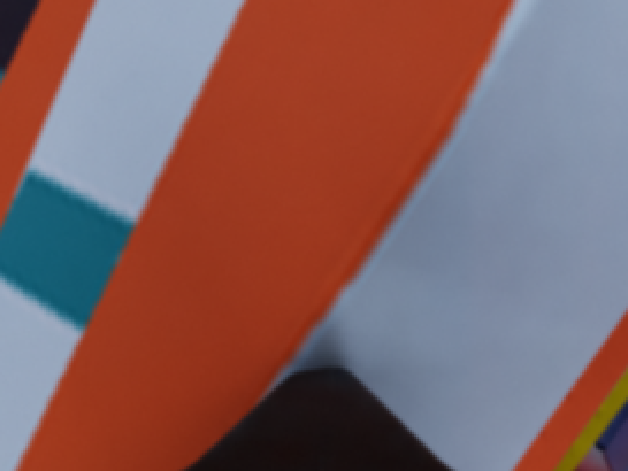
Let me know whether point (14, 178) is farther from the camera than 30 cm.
nope

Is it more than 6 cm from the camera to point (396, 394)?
yep

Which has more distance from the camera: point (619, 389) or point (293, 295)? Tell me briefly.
Point (619, 389).

